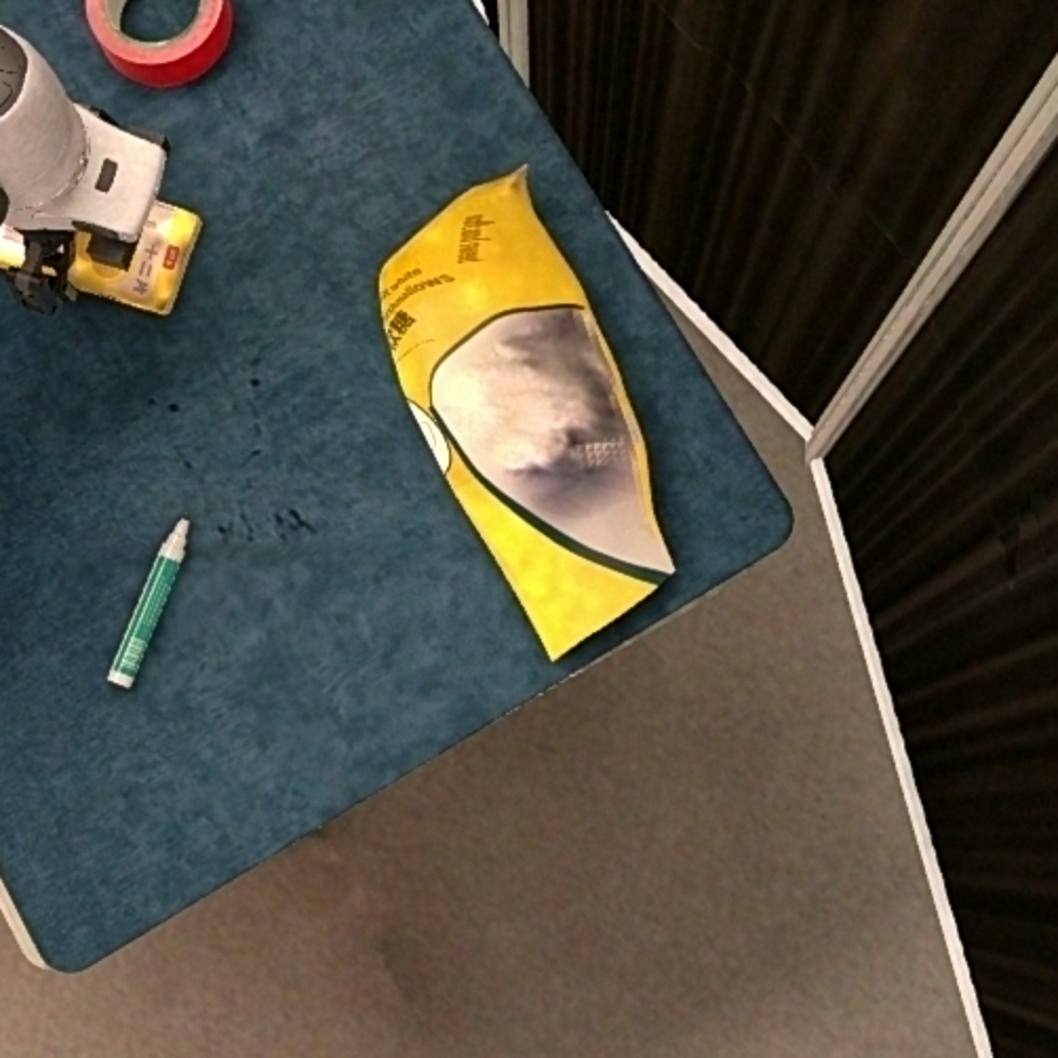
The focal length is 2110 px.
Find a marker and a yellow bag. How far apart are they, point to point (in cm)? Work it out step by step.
Marker: pixel (167, 551), depth ≈ 150.0 cm
Yellow bag: pixel (530, 471), depth ≈ 143.6 cm
Offset across the image ≈ 25.8 cm
Depth offset = 150.0 - 143.6 = 6.4 cm
Distance = √(offset across the image² + depth offset²) = √(25.8² + 6.4²) = 26.6 cm
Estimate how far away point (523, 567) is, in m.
1.448
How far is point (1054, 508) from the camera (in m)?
1.355
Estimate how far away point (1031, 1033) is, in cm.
182.1
